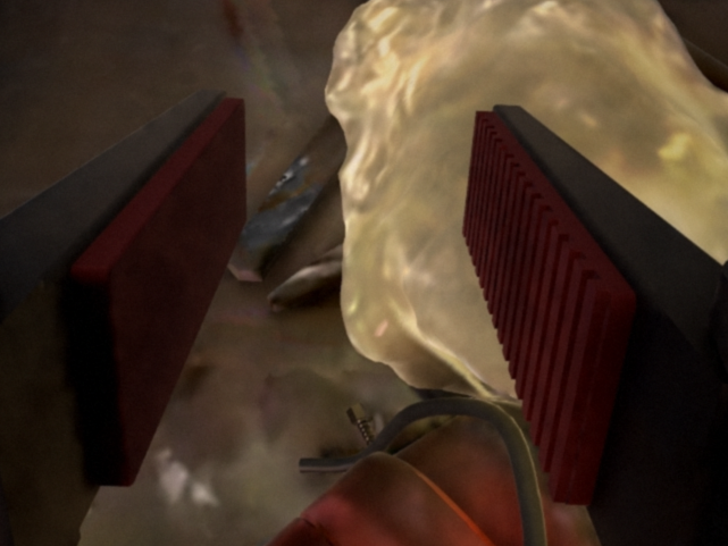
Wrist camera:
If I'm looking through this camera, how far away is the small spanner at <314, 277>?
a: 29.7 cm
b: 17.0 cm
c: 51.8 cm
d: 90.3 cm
a
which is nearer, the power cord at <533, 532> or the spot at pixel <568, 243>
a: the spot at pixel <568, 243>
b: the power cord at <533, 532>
a
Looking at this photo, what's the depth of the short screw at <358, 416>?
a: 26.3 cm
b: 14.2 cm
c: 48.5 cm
a
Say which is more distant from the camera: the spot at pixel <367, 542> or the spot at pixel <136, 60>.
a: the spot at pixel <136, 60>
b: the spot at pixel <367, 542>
a
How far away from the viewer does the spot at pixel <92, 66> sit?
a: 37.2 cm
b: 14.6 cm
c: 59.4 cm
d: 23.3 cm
a
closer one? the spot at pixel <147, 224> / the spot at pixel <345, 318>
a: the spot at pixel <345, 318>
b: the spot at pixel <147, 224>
b
